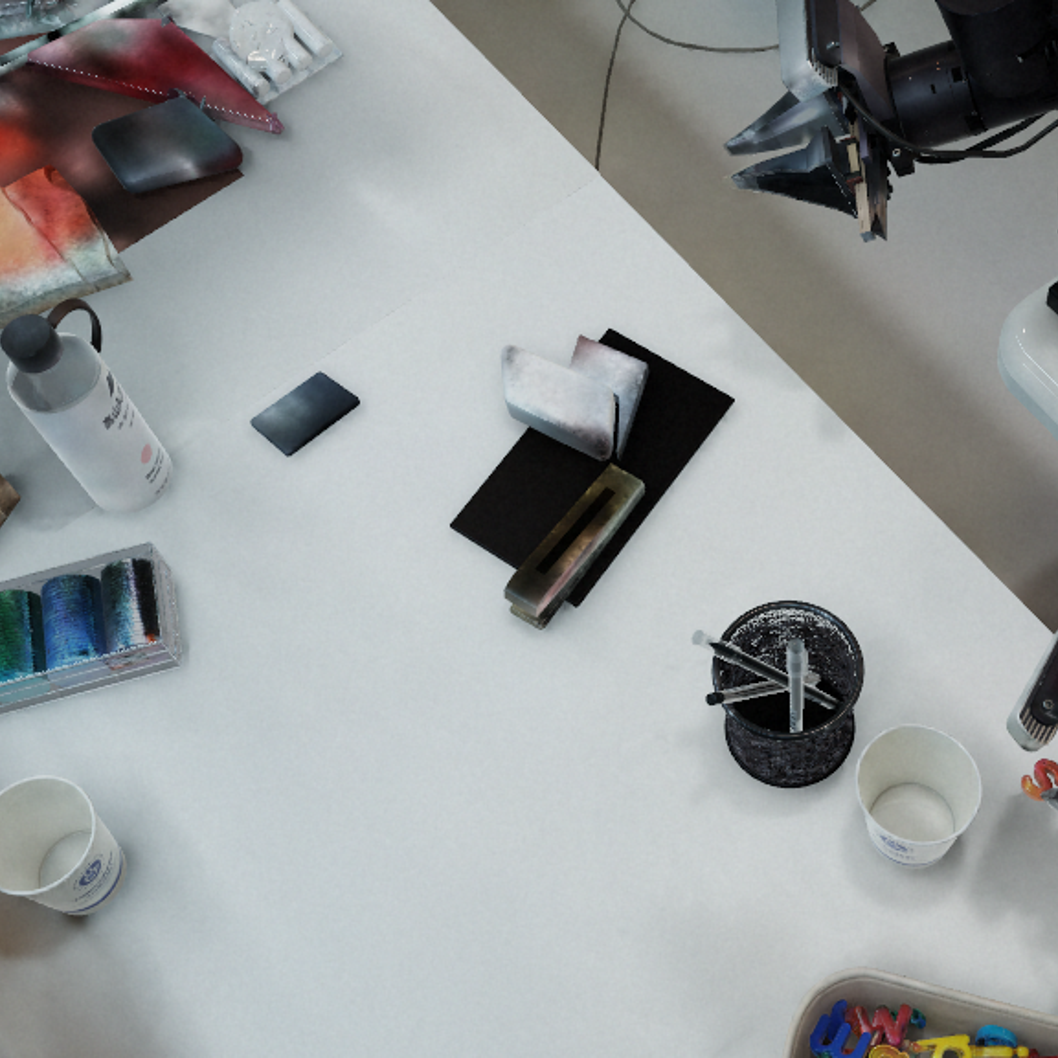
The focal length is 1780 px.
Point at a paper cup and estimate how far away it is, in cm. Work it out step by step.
Pixel: (52, 853)
Opposite edges: (34, 899), (73, 782)
Span in pixels = sqrt((73 - 34)^2 + (899 - 782)^2) = 123 px
True span: about 7.1 cm
Distance from the camera = focal length * true span / span in pixels = 1780 * 7.1 / 123 = 102.7 cm
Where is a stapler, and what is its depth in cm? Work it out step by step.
Pixel: (601, 515)
Opposite edges: (517, 616), (625, 472)
Span in pixels = sqrt((625 - 517)^2 + (616 - 472)^2) = 180 px
True span: about 12.3 cm
Distance from the camera = focal length * true span / span in pixels = 1780 * 12.3 / 180 = 121.6 cm
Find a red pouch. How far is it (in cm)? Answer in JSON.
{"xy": [171, 61], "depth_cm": 140.6}
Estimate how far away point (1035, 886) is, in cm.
108.2
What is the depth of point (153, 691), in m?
1.176
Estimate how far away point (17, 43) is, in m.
1.446
